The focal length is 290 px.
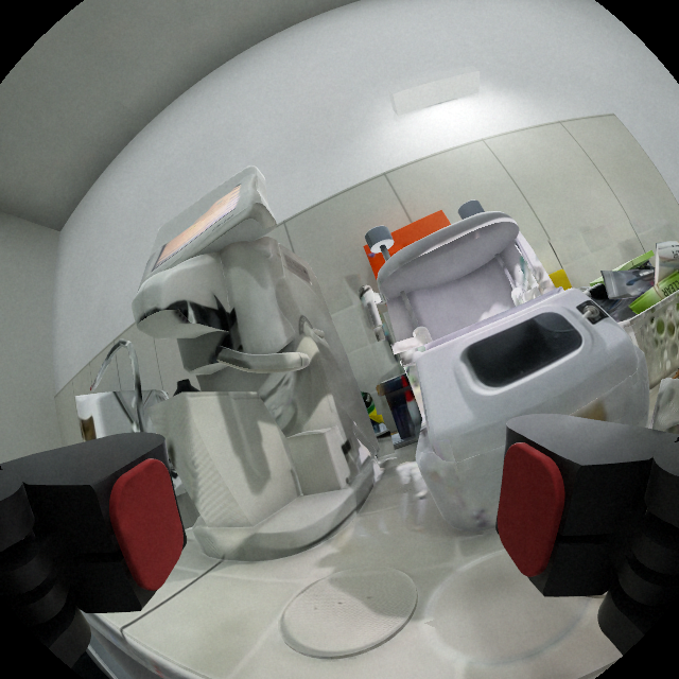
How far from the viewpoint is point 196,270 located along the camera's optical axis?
25.6 centimetres

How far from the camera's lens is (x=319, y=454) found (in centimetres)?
26.4

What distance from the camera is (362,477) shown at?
290 millimetres

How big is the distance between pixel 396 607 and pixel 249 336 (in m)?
0.259

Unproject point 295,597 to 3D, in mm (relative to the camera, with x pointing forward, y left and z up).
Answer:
(125, 26, -154)

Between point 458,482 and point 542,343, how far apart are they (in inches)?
3.82

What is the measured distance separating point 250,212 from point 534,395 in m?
0.281

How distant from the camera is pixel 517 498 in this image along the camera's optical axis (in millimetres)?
60

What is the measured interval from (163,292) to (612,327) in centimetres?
32.7

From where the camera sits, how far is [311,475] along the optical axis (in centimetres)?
26.5

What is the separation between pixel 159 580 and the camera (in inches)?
1.87

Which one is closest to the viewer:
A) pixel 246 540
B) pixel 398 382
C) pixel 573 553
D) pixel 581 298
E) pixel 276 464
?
pixel 573 553

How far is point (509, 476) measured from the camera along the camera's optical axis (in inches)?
2.61

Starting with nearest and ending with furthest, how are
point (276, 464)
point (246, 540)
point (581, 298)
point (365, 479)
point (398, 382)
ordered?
point (581, 298) < point (246, 540) < point (276, 464) < point (365, 479) < point (398, 382)

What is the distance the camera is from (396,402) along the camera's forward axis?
525 millimetres

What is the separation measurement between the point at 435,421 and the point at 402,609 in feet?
0.340

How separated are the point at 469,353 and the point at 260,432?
7.52 inches

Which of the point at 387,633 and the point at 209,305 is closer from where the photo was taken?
the point at 387,633

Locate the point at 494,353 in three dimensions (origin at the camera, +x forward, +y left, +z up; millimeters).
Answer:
(164, -96, -9)

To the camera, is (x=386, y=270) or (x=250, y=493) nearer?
(x=250, y=493)

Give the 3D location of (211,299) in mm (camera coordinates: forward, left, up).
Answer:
(260, 122, 38)

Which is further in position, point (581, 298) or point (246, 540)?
point (246, 540)

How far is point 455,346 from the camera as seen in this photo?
0.184 metres
